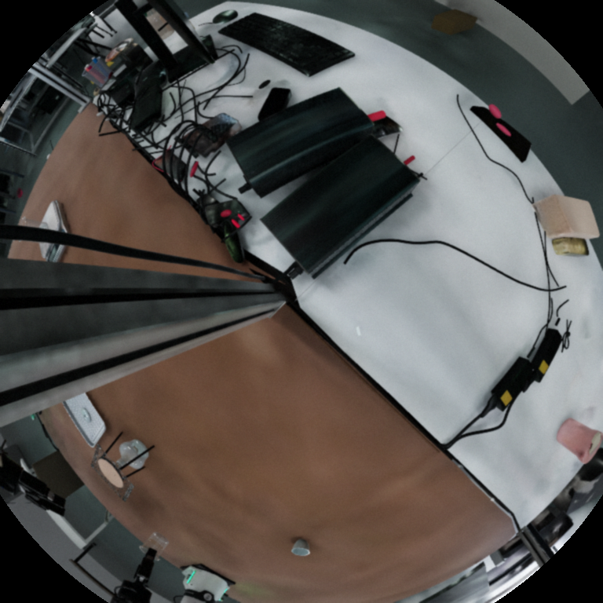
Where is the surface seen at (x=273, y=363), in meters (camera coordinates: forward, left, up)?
(0.420, 0.049, -0.109)

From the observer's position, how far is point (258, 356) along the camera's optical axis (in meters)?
0.422

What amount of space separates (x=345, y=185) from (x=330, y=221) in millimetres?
64

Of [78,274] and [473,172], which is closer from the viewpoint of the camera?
[78,274]

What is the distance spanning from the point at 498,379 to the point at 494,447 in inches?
7.19

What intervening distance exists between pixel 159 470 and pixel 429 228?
0.838 meters

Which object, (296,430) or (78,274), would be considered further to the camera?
(296,430)

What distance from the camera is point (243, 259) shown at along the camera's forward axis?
415mm

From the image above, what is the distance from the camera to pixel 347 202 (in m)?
0.346

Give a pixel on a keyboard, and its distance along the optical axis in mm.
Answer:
(290,41), 380 mm

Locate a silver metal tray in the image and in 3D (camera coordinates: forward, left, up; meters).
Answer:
(77, 403), at (0.498, 0.704, -0.322)

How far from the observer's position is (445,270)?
1.264ft

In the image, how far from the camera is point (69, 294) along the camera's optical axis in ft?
0.206

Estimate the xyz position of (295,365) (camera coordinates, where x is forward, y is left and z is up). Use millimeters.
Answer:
(415, 10, -110)

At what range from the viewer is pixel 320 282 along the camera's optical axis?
0.412 m

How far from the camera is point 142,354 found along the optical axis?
105 millimetres

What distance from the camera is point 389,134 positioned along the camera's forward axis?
1.265 feet

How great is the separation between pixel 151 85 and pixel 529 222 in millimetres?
1026

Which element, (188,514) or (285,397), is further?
(188,514)

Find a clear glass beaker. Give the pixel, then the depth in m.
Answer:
[155, 539], 0.338 m
